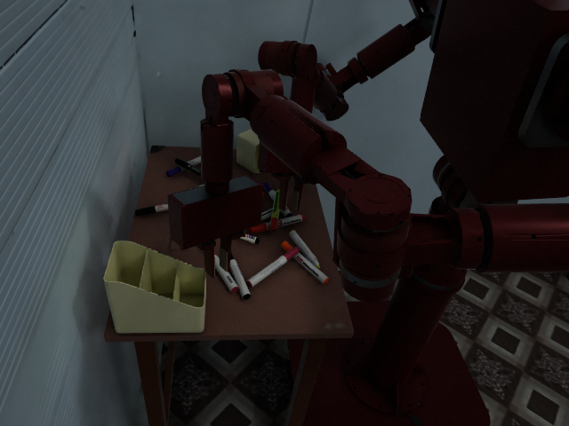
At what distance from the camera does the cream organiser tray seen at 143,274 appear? The camera is 70.7 cm from the cream organiser tray seen at 143,274.
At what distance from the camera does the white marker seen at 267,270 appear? The camera is 85.9 cm from the white marker seen at 267,270.
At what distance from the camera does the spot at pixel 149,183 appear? The camera is 106.4 cm from the spot at pixel 149,183.
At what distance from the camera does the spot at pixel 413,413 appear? The camera is 125.7 cm from the spot at pixel 413,413.
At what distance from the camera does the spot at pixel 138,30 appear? The camera is 122.1 cm from the spot at pixel 138,30.
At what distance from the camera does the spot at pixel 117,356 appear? The camera is 107.0 cm from the spot at pixel 117,356.
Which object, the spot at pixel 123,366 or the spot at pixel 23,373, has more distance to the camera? The spot at pixel 123,366 lies farther out.
